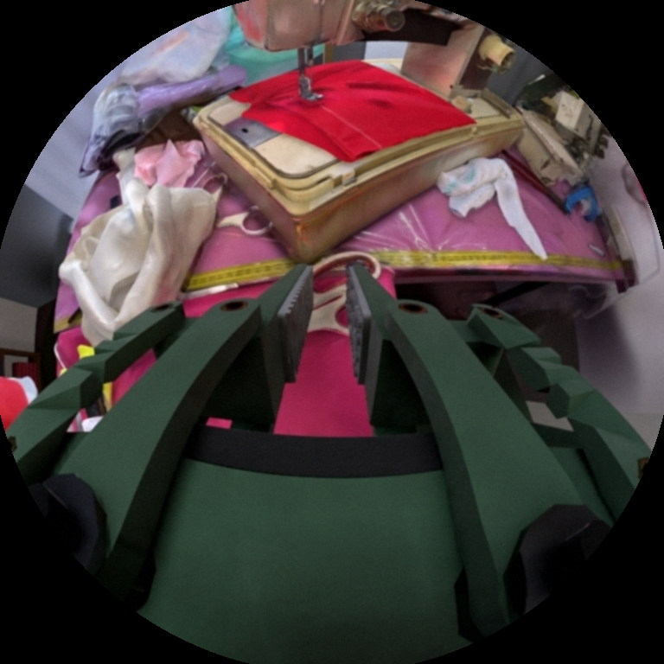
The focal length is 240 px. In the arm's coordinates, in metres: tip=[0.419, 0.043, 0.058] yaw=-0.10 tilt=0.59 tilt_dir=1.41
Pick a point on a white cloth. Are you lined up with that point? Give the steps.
White cloth: at (474, 181)
Where the gripper would land: (327, 318)
Gap right in the picture: about 0.175 m
Gap up in the picture: about 0.174 m
Picture right, in the arm's axes = (cos(yaw), sin(yaw)) = (cos(-0.10), sin(-0.10)) = (0.995, -0.100)
Picture up, in the arm's axes = (-sin(yaw), cos(yaw)) = (0.100, 0.995)
Move = gap right * picture right + gap up * picture up = 0.175 * (0.995, -0.100) + 0.174 * (0.100, 0.995) = (0.192, 0.156) m
Target = tip + move = (0.419, 0.043) + (0.192, 0.156) = (0.611, 0.199) m
Length of the move = sqrt(0.192^2 + 0.156^2) = 0.247 m
Lined up (within 0.02 m)? 0.247 >= 0.02, so no
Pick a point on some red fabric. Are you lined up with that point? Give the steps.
Red fabric: at (358, 106)
Where the gripper would land: (327, 318)
Gap right in the picture: about 0.024 m
Gap up in the picture: about 0.191 m
Picture right, in the arm's axes = (cos(yaw), sin(yaw)) = (cos(-0.10), sin(-0.10)) = (0.995, -0.100)
Picture up, in the arm's axes = (-sin(yaw), cos(yaw)) = (0.100, 0.995)
Move = gap right * picture right + gap up * picture up = 0.024 * (0.995, -0.100) + 0.191 * (0.100, 0.995) = (0.043, 0.188) m
Target = tip + move = (0.419, 0.043) + (0.043, 0.188) = (0.462, 0.231) m
Length of the move = sqrt(0.043^2 + 0.188^2) = 0.193 m
Lined up (within 0.02 m)? 0.193 >= 0.02, so no
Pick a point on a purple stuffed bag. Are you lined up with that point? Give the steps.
Purple stuffed bag: at (213, 92)
Where the gripper would land: (327, 318)
Gap right in the picture: about -0.187 m
Gap up in the picture: about 0.359 m
Picture right, in the arm's axes = (cos(yaw), sin(yaw)) = (cos(-0.10), sin(-0.10)) = (0.995, -0.100)
Picture up, in the arm's axes = (-sin(yaw), cos(yaw)) = (0.100, 0.995)
Move = gap right * picture right + gap up * picture up = -0.187 * (0.995, -0.100) + 0.359 * (0.100, 0.995) = (-0.150, 0.376) m
Target = tip + move = (0.419, 0.043) + (-0.150, 0.376) = (0.269, 0.419) m
Length of the move = sqrt((-0.150)^2 + 0.376^2) = 0.405 m
Lined up (within 0.02 m)? 0.405 >= 0.02, so no
